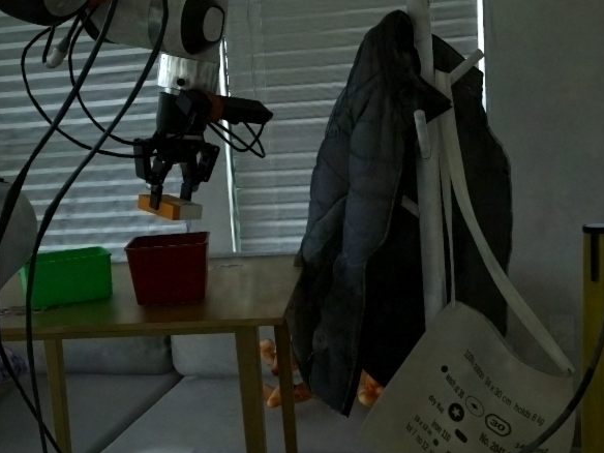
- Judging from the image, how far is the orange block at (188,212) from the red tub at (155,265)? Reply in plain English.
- Straight line: 0.12 metres.
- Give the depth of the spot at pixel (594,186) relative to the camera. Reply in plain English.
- The depth is 2.30 metres.
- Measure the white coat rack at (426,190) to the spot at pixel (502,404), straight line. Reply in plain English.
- Around 0.37 metres, point to point.
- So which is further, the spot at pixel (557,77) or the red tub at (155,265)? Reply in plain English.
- The spot at pixel (557,77) is the more distant one.
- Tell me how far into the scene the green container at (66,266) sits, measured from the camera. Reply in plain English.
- The green container at (66,266) sits about 1.24 metres away.
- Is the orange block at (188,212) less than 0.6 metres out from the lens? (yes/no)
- no
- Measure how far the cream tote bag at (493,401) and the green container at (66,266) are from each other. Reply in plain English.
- Somewhere around 0.73 metres.
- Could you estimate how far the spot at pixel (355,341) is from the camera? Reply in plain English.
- Close to 1.28 metres.
